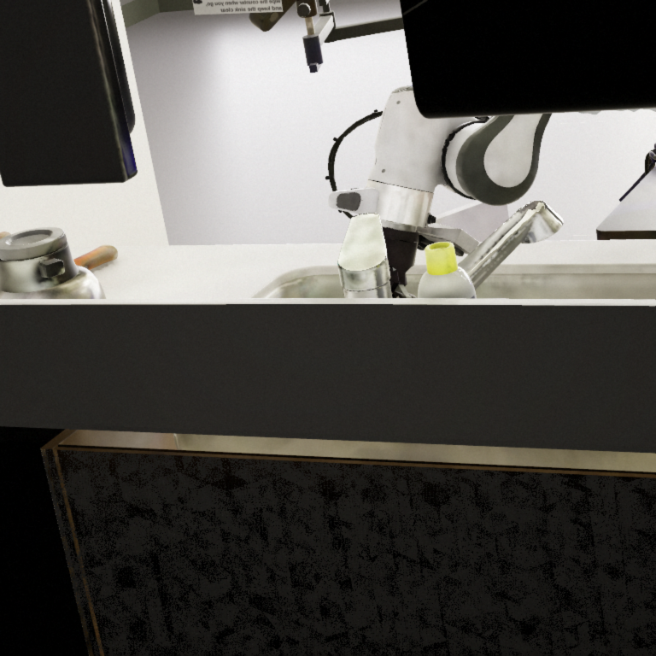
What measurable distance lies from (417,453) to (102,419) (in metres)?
0.377

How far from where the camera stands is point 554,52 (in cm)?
180.2

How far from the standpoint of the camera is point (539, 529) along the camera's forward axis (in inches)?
79.71

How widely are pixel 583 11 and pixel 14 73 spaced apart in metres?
0.672

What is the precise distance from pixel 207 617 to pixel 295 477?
25.3cm

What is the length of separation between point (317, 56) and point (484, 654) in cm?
110.6

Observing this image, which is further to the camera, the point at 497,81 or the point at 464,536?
the point at 464,536

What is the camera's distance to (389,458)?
2210 millimetres

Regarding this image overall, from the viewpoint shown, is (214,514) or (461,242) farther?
(461,242)

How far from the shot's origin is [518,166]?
2302mm

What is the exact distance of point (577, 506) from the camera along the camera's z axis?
78.09 inches

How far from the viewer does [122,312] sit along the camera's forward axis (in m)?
2.142

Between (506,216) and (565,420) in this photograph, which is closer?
(565,420)

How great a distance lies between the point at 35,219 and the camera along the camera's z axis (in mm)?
4080

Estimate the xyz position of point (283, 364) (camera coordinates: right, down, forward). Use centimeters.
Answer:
(-5.0, 4.0, 207.3)

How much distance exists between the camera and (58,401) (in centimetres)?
223.4

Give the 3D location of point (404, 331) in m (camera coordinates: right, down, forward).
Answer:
(0.082, 0.004, 1.990)
